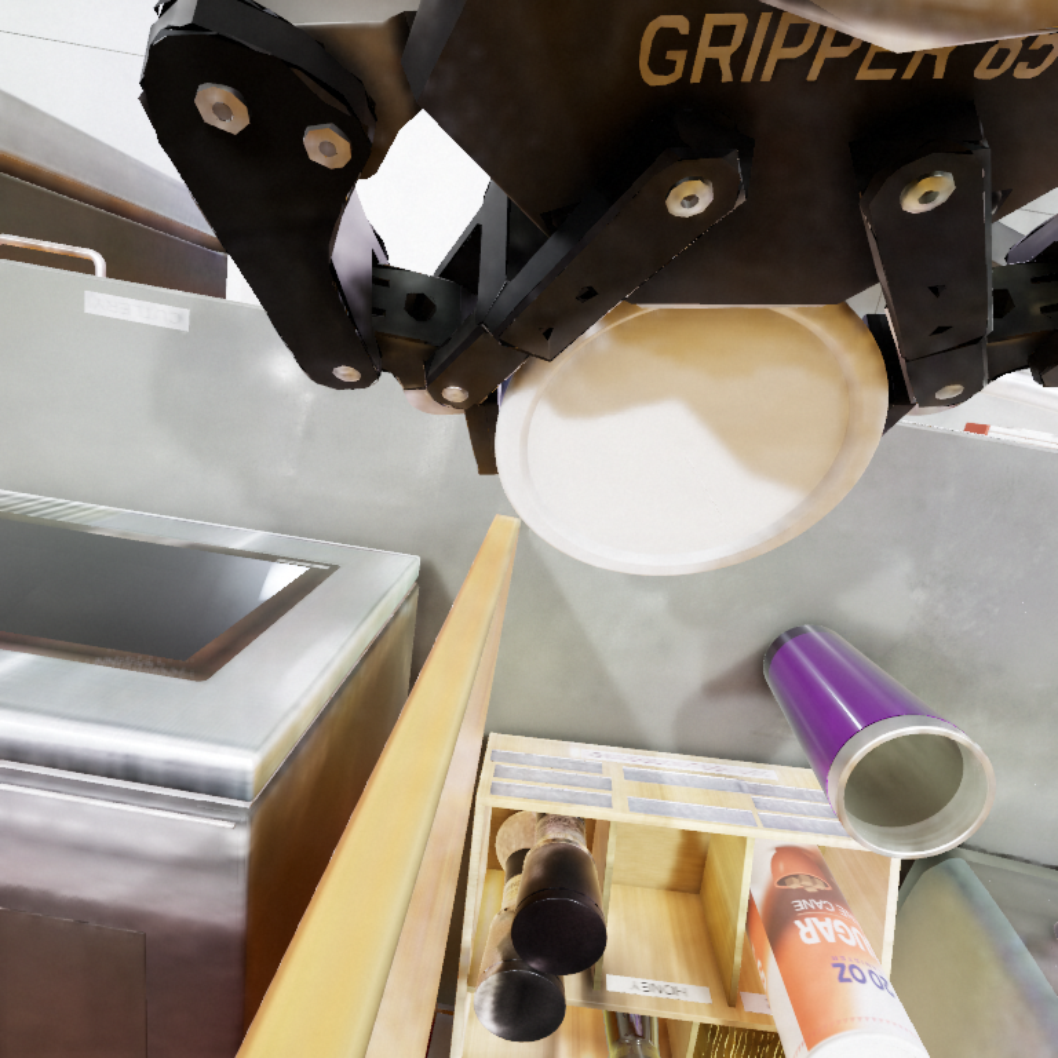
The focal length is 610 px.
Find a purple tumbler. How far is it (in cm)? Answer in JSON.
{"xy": [893, 755], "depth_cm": 40.1}
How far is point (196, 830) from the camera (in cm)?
22.0
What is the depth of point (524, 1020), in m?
0.387
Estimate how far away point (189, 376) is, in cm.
45.9
